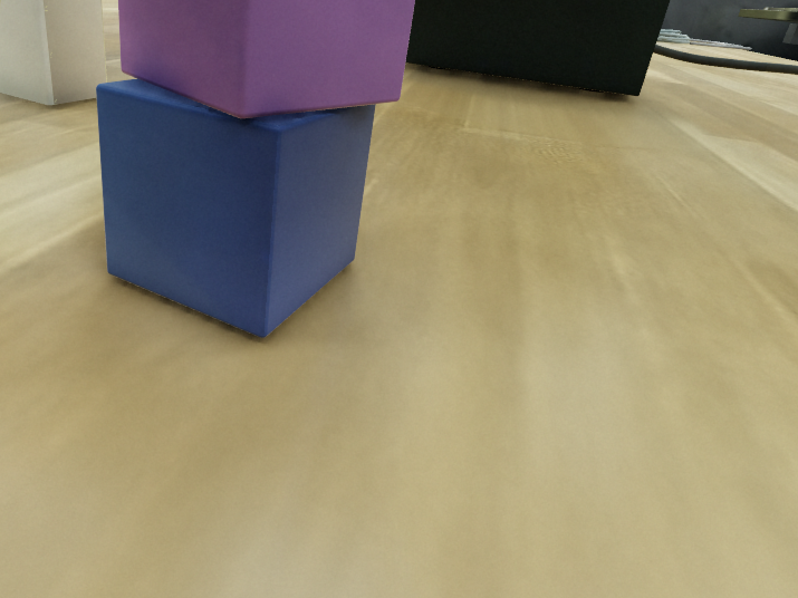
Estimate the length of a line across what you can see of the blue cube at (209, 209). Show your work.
Physical size ≈ 3.5 cm
Opposite edges: (102, 198), (359, 225)
Size in the image = √((359 − 102)² + (225 − 198)²) = 258 px
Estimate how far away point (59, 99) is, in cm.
15.6
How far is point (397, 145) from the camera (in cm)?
15.3
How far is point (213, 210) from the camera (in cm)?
6.2
